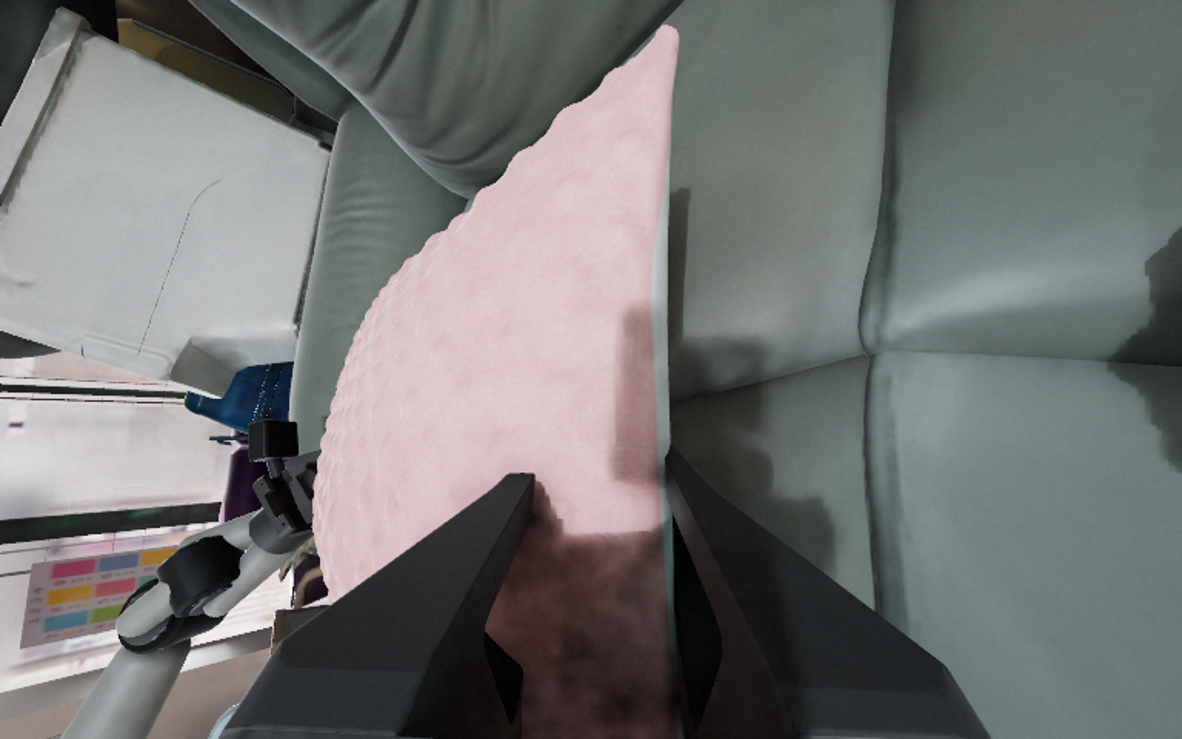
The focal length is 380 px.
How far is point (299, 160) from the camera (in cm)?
60.5
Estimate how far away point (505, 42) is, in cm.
31.8
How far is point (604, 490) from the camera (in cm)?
8.5
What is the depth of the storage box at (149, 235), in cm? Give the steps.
Actual size ~ 41.5 cm
Opposite edges: (108, 364), (199, 81)
Size in pixels = sqrt((199 - 108)**2 + (364 - 81)**2) = 297 px
Depth = focal length * actual size / size in pixels = 380 * 41.5 / 297 = 53.1 cm
